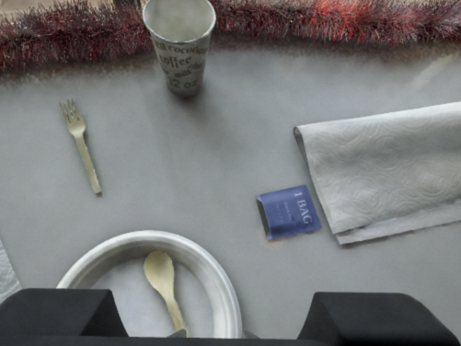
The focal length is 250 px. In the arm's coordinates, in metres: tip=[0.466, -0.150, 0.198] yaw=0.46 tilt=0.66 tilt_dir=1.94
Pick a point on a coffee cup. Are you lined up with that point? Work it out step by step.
Coffee cup: pixel (173, 19)
Where the gripper would land if it went straight down: (205, 301)
Gap right in the image ≈ -0.053 m
Gap up in the image ≈ 0.366 m
Image right, in the arm's axes = (cos(yaw), sin(yaw)) = (cos(0.46), sin(0.46)) = (0.896, 0.444)
Image up, in the arm's axes = (-sin(yaw), cos(yaw)) = (-0.444, 0.896)
Move = gap right * image right + gap up * image up = -0.053 * (0.896, 0.444) + 0.366 * (-0.444, 0.896) = (-0.210, 0.304) m
Target = tip + move = (0.466, -0.150) + (-0.210, 0.304) = (0.256, 0.154) m
Distance to move = sqrt((-0.210)^2 + 0.304^2) = 0.369 m
Lined up (within 0.02 m)? 0.369 >= 0.02, so no
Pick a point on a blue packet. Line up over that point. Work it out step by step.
Blue packet: pixel (296, 210)
Where the gripper would land if it went straight down: (205, 301)
Gap right in the image ≈ 0.125 m
Gap up in the image ≈ 0.118 m
Image right, in the arm's axes = (cos(yaw), sin(yaw)) = (cos(0.46), sin(0.46)) = (0.896, 0.444)
Image up, in the arm's axes = (-sin(yaw), cos(yaw)) = (-0.444, 0.896)
Move = gap right * image right + gap up * image up = 0.125 * (0.896, 0.444) + 0.118 * (-0.444, 0.896) = (0.060, 0.161) m
Target = tip + move = (0.466, -0.150) + (0.060, 0.161) = (0.526, 0.011) m
Distance to move = sqrt(0.060^2 + 0.161^2) = 0.172 m
Lined up before moving (within 0.02 m)? 0.172 >= 0.02, so no
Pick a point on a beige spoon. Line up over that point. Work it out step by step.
Beige spoon: pixel (163, 282)
Where the gripper would land if it went straight down: (205, 301)
Gap right in the image ≈ -0.052 m
Gap up in the image ≈ 0.022 m
Image right, in the arm's axes = (cos(yaw), sin(yaw)) = (cos(0.46), sin(0.46)) = (0.896, 0.444)
Image up, in the arm's axes = (-sin(yaw), cos(yaw)) = (-0.444, 0.896)
Move = gap right * image right + gap up * image up = -0.052 * (0.896, 0.444) + 0.022 * (-0.444, 0.896) = (-0.056, -0.003) m
Target = tip + move = (0.466, -0.150) + (-0.056, -0.003) = (0.410, -0.153) m
Distance to move = sqrt((-0.056)^2 + (-0.003)^2) = 0.056 m
Lined up before moving (within 0.02 m)? 0.056 >= 0.02, so no
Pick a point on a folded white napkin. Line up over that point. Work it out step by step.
Folded white napkin: pixel (369, 176)
Where the gripper would land if it went straight down: (205, 301)
Gap right in the image ≈ 0.237 m
Gap up in the image ≈ 0.170 m
Image right, in the arm's axes = (cos(yaw), sin(yaw)) = (cos(0.46), sin(0.46)) = (0.896, 0.444)
Image up, in the arm's axes = (-sin(yaw), cos(yaw)) = (-0.444, 0.896)
Move = gap right * image right + gap up * image up = 0.237 * (0.896, 0.444) + 0.170 * (-0.444, 0.896) = (0.137, 0.258) m
Target = tip + move = (0.466, -0.150) + (0.137, 0.258) = (0.603, 0.108) m
Distance to move = sqrt(0.137^2 + 0.258^2) = 0.292 m
Lined up before moving (within 0.02 m)? 0.292 >= 0.02, so no
